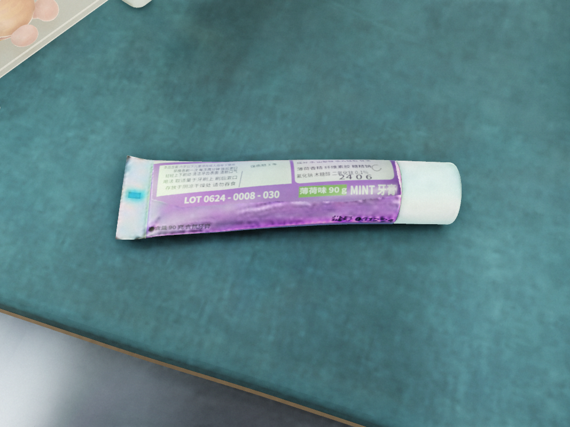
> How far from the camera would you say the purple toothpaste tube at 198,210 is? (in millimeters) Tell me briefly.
337 millimeters or so.
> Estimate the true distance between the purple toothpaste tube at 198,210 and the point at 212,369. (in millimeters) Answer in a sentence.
It comes to 75 millimeters.
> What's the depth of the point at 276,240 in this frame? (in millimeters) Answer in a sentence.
That's 351 millimeters.
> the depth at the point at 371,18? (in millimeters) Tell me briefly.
Roughly 442 millimeters.
